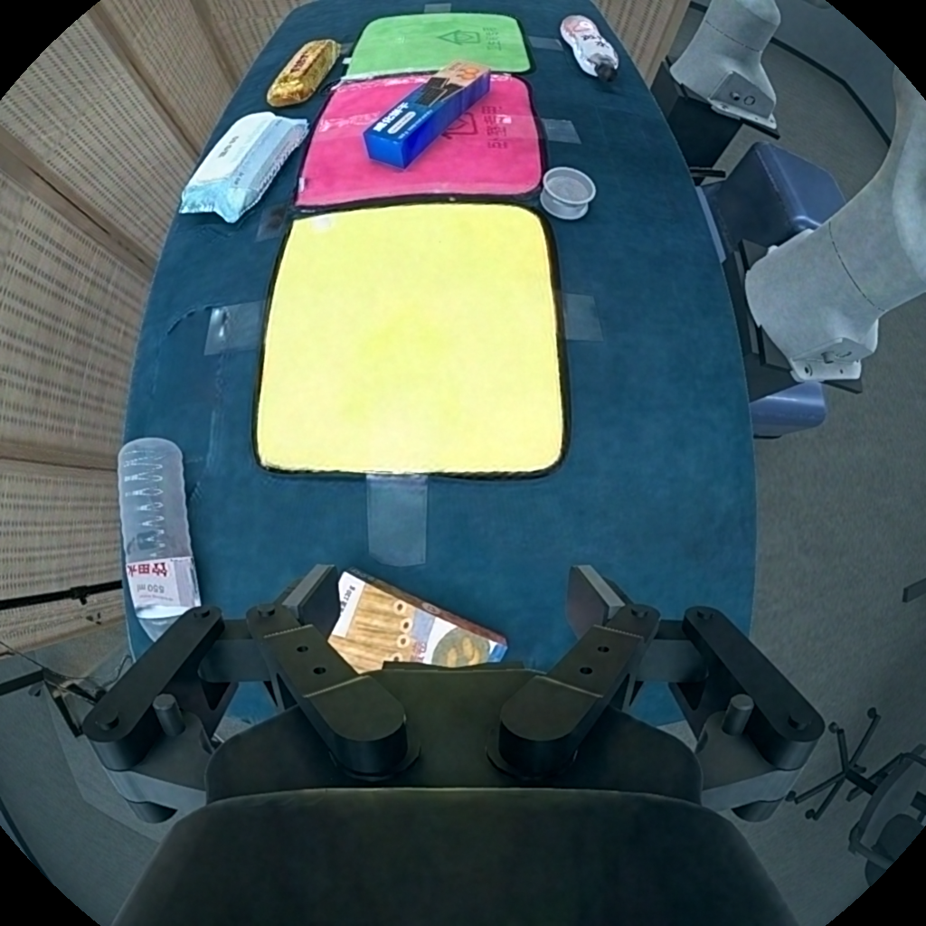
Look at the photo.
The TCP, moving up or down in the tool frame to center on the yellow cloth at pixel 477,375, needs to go 10 centimetres up.
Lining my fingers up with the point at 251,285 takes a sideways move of 22 centimetres left.
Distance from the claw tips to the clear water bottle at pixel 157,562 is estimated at 30 centimetres.
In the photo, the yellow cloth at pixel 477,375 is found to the right of the gripper.
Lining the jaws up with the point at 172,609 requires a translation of 26 centimetres left and 10 centimetres down.
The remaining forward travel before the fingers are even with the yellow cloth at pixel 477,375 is 22 centimetres.
